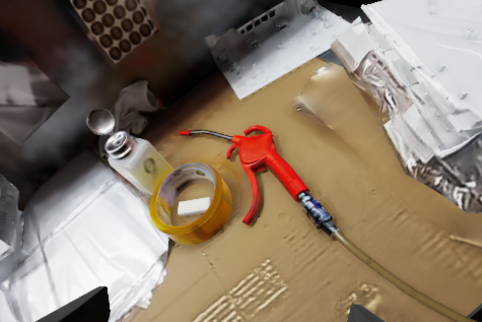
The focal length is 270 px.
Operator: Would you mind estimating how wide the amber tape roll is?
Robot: 100 millimeters.
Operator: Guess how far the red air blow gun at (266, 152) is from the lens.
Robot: 355 millimeters.
